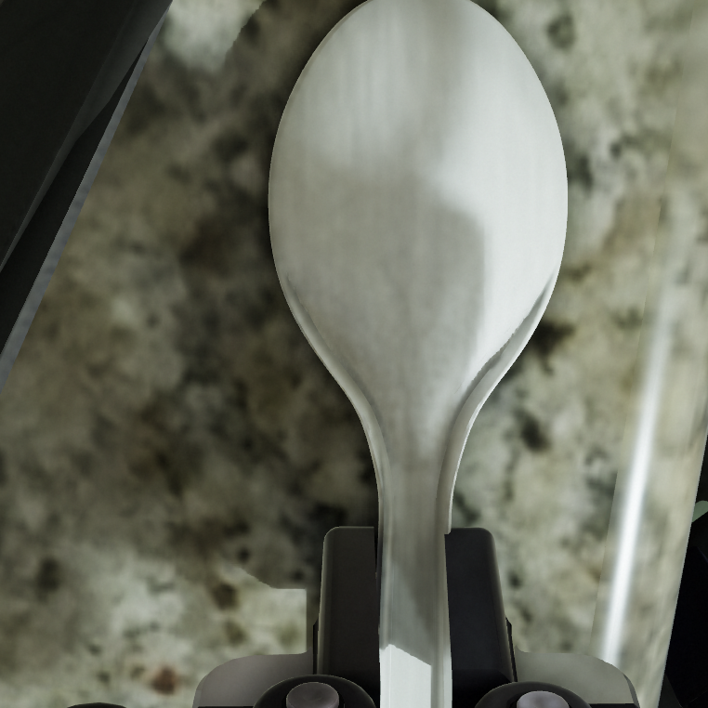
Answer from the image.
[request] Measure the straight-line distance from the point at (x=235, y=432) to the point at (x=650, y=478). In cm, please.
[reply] 5.9 cm.
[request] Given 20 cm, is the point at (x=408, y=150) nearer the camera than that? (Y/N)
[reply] Y.
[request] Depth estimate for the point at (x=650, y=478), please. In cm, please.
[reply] 15.9 cm.
